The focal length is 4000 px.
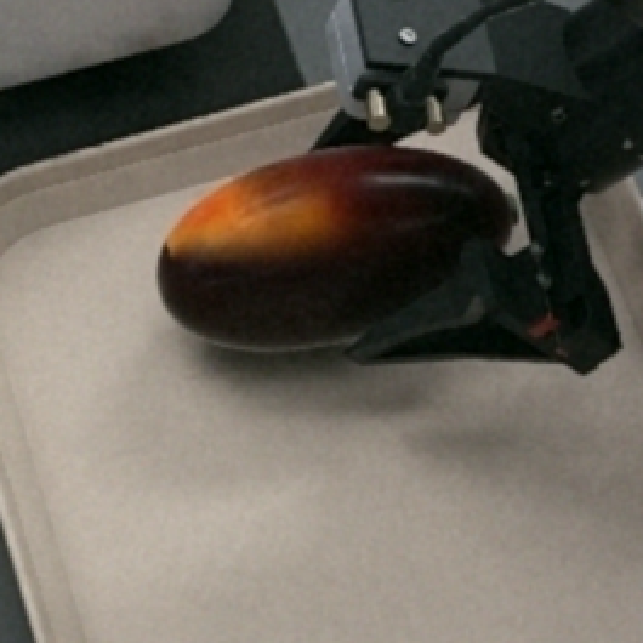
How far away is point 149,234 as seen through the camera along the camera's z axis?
1438mm

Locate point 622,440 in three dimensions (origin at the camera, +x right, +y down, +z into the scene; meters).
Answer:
(0.103, 0.041, 1.371)

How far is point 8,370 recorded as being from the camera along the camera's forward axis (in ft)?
4.62

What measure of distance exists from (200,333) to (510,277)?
127mm

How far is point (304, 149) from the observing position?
4.766 feet

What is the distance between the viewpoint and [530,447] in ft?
4.50

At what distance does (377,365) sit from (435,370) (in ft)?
0.12

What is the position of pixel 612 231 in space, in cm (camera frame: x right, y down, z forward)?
(10.3, -3.2, 141.6)

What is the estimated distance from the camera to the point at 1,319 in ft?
4.66

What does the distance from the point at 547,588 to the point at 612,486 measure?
0.151 feet

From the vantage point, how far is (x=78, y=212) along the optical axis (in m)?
1.44

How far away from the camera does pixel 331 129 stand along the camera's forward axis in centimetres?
140.2

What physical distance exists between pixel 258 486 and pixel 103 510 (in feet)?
0.18

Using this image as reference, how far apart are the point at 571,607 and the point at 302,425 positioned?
11.9 cm

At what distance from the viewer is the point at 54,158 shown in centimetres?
144.0

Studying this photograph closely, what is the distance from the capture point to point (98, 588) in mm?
1352

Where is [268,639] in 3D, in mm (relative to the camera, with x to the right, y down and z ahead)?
(-18, 106, 1336)
